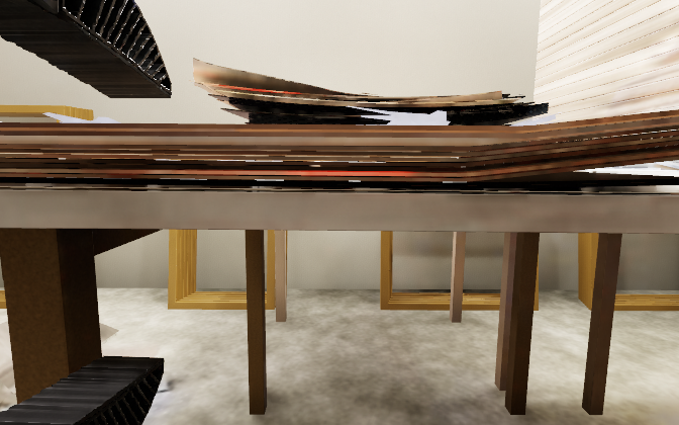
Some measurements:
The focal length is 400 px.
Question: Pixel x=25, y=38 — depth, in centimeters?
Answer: approximately 11.6 cm

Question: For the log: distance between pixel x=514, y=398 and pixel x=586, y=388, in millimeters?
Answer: approximately 258 mm

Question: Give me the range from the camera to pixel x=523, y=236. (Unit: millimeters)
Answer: approximately 1233 mm

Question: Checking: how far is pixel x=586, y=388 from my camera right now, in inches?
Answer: approximately 52.3 in

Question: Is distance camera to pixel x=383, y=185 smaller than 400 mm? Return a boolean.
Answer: true

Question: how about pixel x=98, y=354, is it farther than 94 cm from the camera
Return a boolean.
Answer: false

